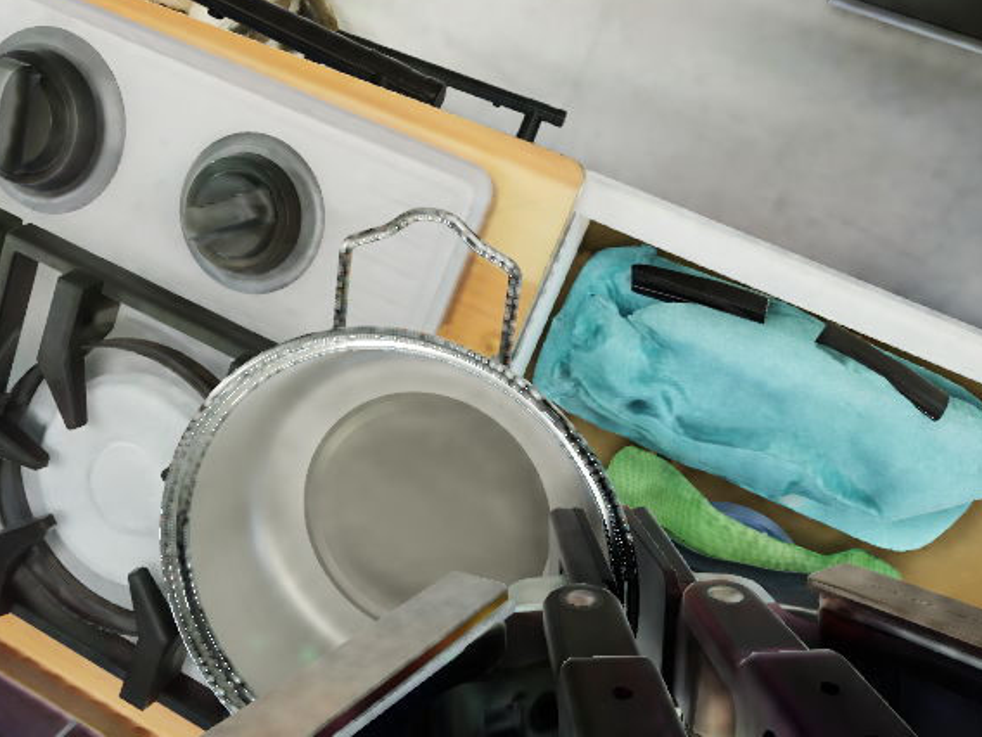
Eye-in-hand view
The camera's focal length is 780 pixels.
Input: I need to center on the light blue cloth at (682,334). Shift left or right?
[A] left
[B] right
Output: B
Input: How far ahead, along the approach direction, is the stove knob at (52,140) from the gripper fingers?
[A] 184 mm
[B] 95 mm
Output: B
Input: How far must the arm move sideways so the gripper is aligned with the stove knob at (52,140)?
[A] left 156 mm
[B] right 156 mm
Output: A
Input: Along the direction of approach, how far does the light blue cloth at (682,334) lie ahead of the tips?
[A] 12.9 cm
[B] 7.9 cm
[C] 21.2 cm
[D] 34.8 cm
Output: A
